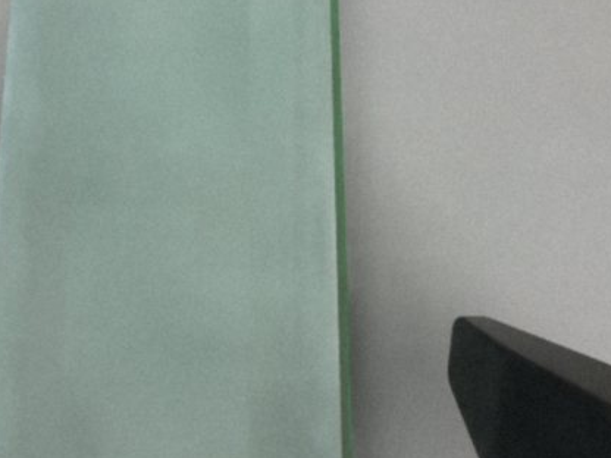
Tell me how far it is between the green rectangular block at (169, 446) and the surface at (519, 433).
About 5.4 cm.
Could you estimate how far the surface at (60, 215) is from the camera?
About 10.0 cm.
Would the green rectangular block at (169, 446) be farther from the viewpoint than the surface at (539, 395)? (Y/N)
Y.
